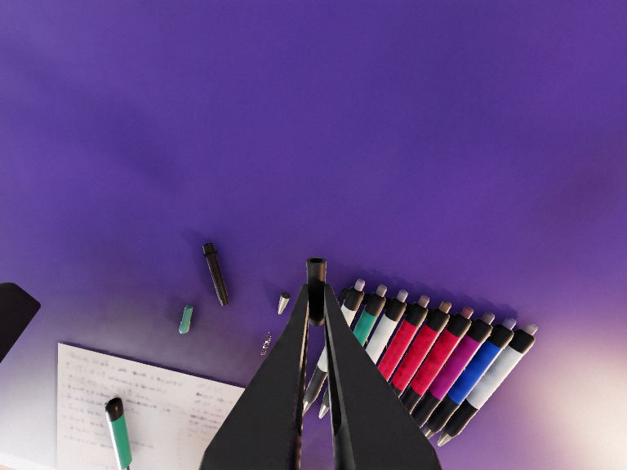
Which is farther out, the white pen at (350, 294) or the surface at (316, 296)? Answer: the white pen at (350, 294)
depth from camera for the red pen at (443, 348)
Answer in inches. Round it. Don't use digits. Answer: six inches
I want to know how far the surface at (61, 359) is from the camera. Answer in inches. Round it. Don't use digits. Answer: seven inches
How much farther than the green pen at (375, 299) is the surface at (136, 427) from the camera? Answer in inches. Round it. Don't use digits. Answer: two inches
Am I right that the surface at (77, 452) is closer to the camera than the surface at (37, 303), or not? Answer: no
How far away from the viewer does the surface at (382, 331) sit? Answer in inches. Round it. Don't use digits. Answer: six inches
what is distance of the surface at (189, 391) to the camera
Answer in inches. Round it. Don't use digits. Answer: eight inches
What distance separates the red pen at (443, 348) from the green pen at (375, 299)? Answer in inches. Round it. Don't use digits. Answer: three inches
